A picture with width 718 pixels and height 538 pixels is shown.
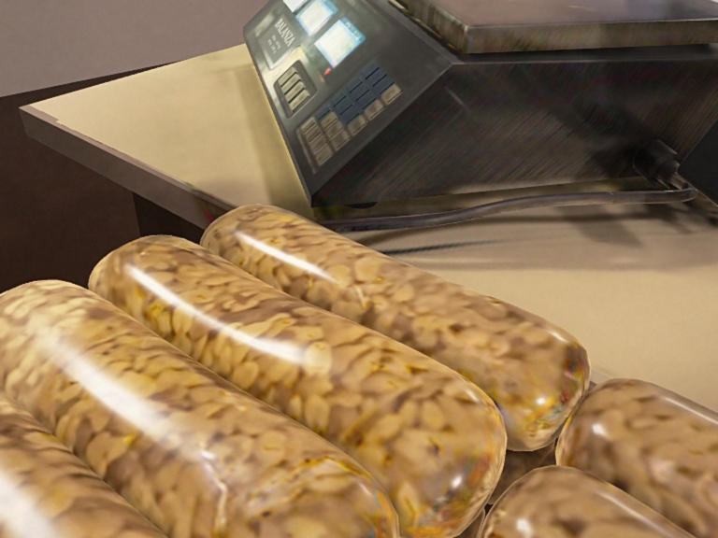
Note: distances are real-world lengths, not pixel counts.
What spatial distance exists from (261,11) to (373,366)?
0.469 meters

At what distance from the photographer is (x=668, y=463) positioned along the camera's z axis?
0.167 meters

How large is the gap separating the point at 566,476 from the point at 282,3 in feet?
1.573

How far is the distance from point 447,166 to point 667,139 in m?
0.139

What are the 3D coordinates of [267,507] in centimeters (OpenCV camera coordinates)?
(-2.2, 5.7, 14.6)

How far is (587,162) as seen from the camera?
355 mm

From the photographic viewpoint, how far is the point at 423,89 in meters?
0.305

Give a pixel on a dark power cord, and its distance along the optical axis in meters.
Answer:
(403, 223), 0.304 meters

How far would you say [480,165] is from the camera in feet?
1.102

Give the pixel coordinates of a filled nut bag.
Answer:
[355, 383]

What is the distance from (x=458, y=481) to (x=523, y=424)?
0.038 m

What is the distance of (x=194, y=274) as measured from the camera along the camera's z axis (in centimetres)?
22.1

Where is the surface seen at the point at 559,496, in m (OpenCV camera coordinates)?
(0.051, 0.058, 0.156)

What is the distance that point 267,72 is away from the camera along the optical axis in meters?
0.460

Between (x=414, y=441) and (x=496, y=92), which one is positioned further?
(x=496, y=92)

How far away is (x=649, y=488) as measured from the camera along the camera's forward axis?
6.52 inches

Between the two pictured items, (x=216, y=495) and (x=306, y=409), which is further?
(x=306, y=409)

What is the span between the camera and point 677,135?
36.1 centimetres

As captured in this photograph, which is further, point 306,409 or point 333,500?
point 306,409
